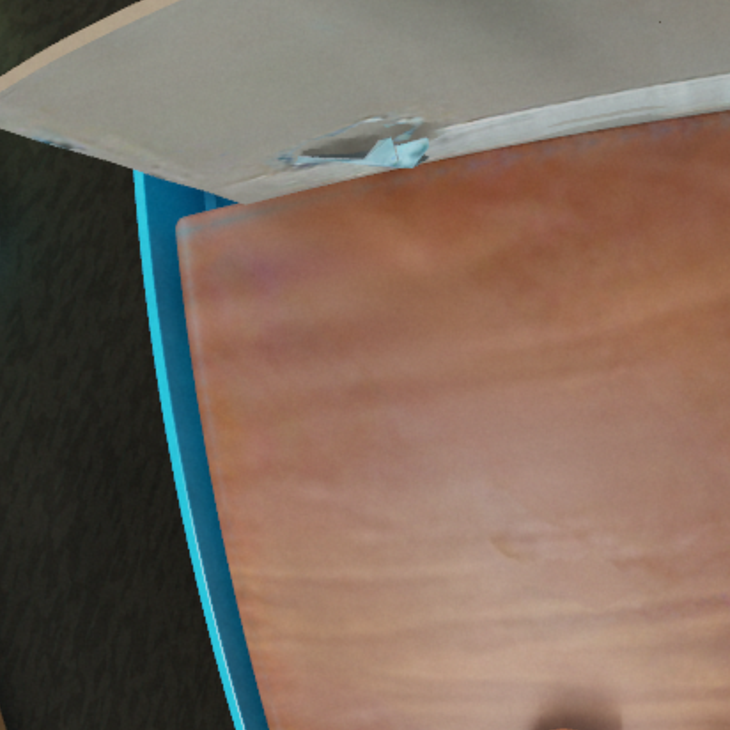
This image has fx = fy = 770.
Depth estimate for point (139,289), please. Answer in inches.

36.4 in

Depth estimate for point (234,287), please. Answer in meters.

0.334 m

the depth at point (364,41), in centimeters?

18.0 cm

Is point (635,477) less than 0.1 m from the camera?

no

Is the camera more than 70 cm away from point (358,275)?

no

